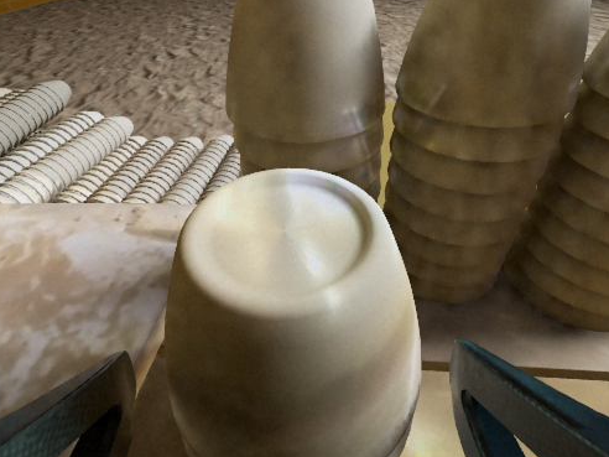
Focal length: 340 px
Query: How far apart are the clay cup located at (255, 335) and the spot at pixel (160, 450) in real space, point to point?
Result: approx. 12.7 centimetres
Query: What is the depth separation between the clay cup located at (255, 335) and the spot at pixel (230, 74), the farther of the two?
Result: approx. 7.1 centimetres
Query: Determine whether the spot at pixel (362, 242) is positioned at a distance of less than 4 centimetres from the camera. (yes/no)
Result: no
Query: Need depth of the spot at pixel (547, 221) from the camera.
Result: approx. 16.4 centimetres
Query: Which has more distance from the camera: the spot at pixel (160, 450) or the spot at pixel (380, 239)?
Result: the spot at pixel (160, 450)
